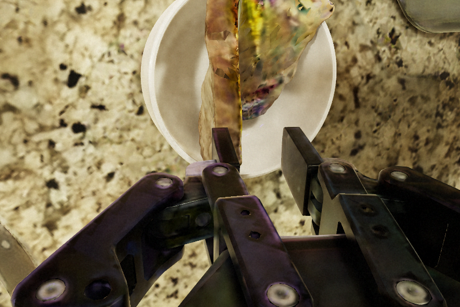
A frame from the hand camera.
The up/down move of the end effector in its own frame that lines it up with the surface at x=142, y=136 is 1.0 in down.
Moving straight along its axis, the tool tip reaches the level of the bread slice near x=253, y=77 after 2.2 in.
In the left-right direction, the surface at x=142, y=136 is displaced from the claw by 2.3 in left.
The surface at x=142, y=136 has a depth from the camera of 9.8 in.
